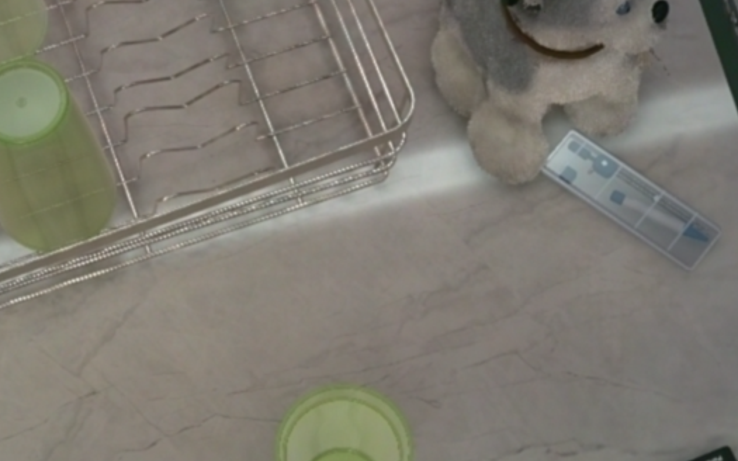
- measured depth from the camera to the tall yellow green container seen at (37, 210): 4 feet
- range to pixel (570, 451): 4 feet
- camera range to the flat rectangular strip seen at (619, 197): 5 feet
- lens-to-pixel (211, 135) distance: 5 feet
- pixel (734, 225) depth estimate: 5 feet
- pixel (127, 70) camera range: 5 feet
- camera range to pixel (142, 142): 5 feet
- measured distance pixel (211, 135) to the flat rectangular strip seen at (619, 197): 1 foot
